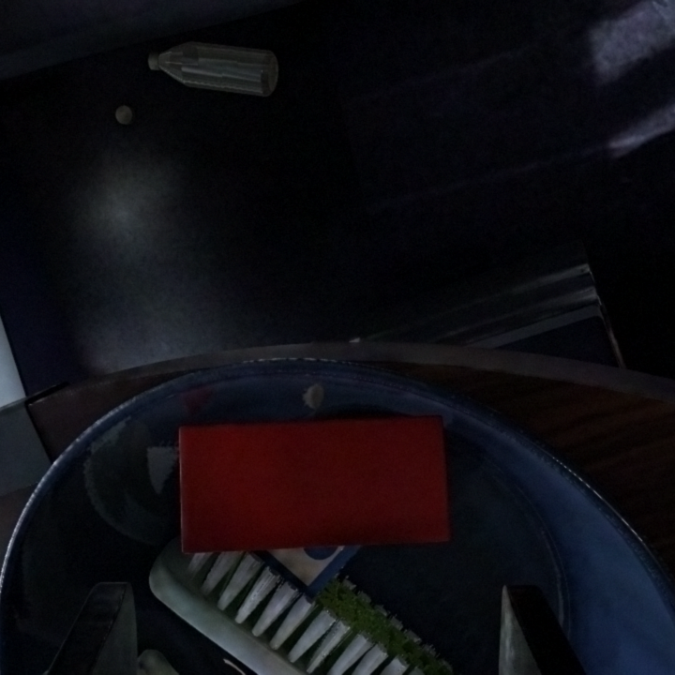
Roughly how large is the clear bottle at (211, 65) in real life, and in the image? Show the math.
Physical span ≈ 20.7 cm
Edge pixels: (148, 58), (278, 74)
Apparent span = sqrt((278 - 148)^2 + (74 - 58)^2) = 131 px
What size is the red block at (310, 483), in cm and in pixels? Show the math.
Physical span ≈ 6.1 cm
Edge pixels: (180, 490), (446, 477)
Apparent span = sqrt((446 - 180)^2 + (490 - 477)^2) = 266 px
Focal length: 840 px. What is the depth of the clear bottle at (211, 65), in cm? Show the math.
Distance = focal length * physical span / apparent span = 840 * 20.7 / 131 = 132.7 cm
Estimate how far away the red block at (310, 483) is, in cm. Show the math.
Distance = focal length * physical span / apparent span = 840 * 6.1 / 266 = 19.3 cm
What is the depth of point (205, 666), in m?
0.270
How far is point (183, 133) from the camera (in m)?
1.368
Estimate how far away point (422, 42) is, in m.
1.241
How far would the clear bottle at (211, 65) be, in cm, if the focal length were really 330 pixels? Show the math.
Distance = focal length * physical span / apparent span = 330 * 20.7 / 131 = 52.1 cm
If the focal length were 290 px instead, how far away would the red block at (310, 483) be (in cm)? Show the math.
Distance = focal length * physical span / apparent span = 290 * 6.1 / 266 = 6.7 cm
